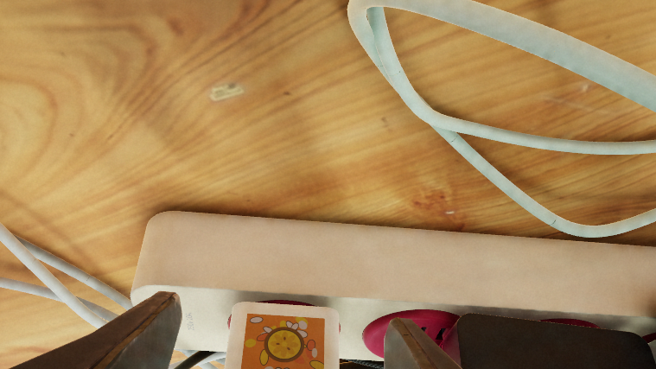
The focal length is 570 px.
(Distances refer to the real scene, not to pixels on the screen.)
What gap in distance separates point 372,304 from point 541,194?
0.209 feet

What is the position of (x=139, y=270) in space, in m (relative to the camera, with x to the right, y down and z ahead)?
(-0.058, 0.027, 0.176)

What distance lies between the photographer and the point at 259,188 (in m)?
0.180

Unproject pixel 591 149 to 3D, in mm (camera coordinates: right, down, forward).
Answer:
(74, -10, 159)

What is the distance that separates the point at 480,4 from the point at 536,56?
0.075m

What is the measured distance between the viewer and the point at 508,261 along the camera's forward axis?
0.187 meters

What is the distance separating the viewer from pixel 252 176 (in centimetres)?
17.6

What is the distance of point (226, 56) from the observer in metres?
0.141

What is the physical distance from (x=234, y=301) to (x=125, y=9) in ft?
0.296

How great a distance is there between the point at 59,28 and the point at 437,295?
128 millimetres

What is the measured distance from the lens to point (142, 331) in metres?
0.114

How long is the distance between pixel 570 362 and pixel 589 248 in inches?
1.77

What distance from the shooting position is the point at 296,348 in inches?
6.28

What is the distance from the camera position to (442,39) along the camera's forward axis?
5.37 inches

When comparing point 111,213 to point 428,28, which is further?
point 111,213

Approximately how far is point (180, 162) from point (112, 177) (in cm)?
2.4

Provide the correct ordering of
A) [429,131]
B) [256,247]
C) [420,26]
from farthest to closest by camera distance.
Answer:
[256,247] → [429,131] → [420,26]

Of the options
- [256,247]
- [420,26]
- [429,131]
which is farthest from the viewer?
[256,247]

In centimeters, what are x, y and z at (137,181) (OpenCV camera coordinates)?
(-6.0, -0.1, 17.9)

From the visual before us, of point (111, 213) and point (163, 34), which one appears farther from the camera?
point (111, 213)

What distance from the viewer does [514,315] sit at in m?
0.180

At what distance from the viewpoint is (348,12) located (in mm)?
106

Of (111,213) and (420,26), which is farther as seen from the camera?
(111,213)
